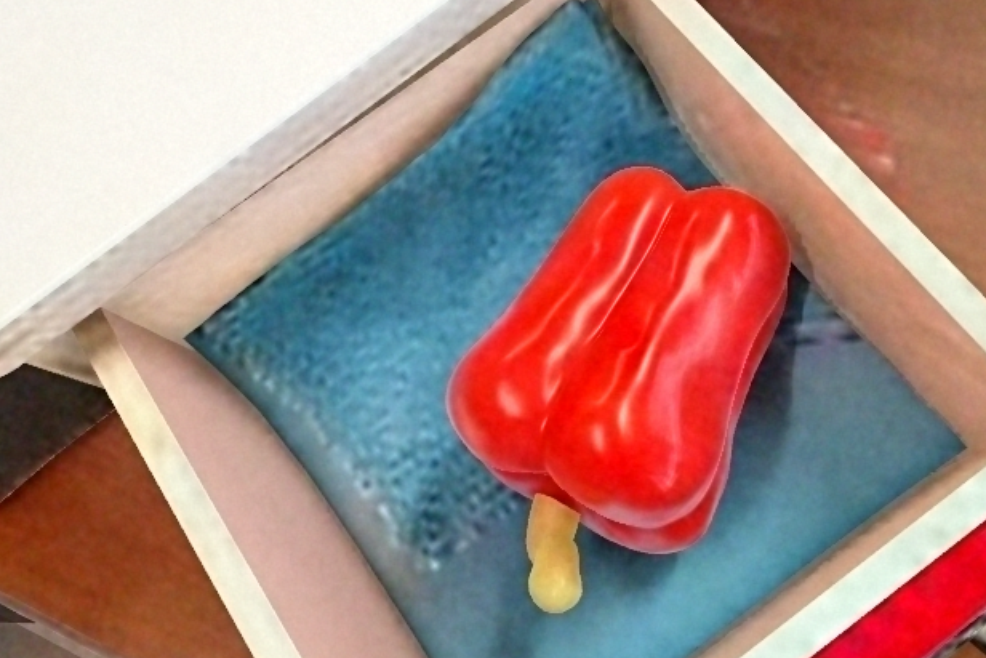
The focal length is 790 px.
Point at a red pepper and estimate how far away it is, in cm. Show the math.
Pixel: (641, 324)
Edge pixels: (532, 598), (672, 177)
Size in the image = √((672 − 532)² + (598 − 177)²) = 444 px
Real size ≈ 7.0 cm
Distance from the camera = focal length × real size / size in the image = 790 × 7.0 / 444 = 12.5 cm
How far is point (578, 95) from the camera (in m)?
0.145
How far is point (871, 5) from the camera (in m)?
0.217
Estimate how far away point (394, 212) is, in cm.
14.8
